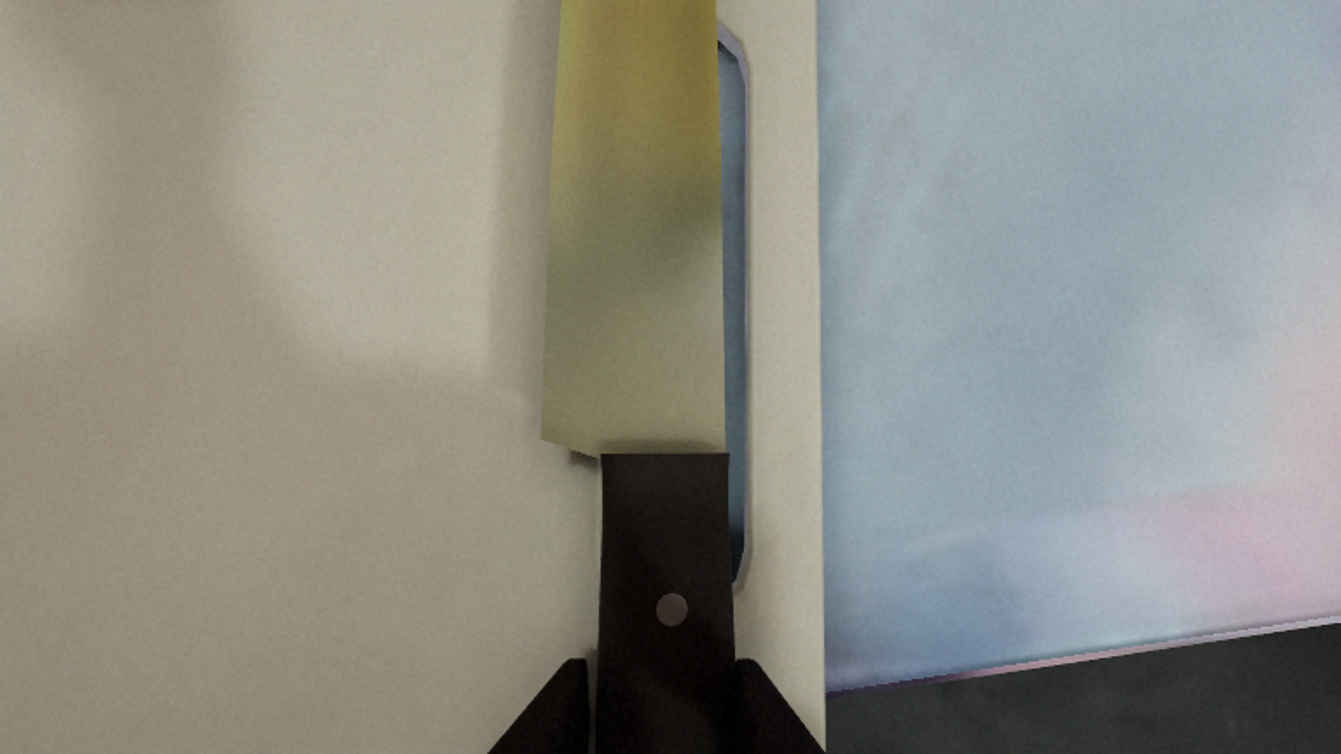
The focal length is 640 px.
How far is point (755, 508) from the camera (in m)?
0.124
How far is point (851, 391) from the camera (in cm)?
13.6
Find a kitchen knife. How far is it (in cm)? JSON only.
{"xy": [603, 383], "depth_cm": 10.5}
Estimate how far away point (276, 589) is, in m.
0.122
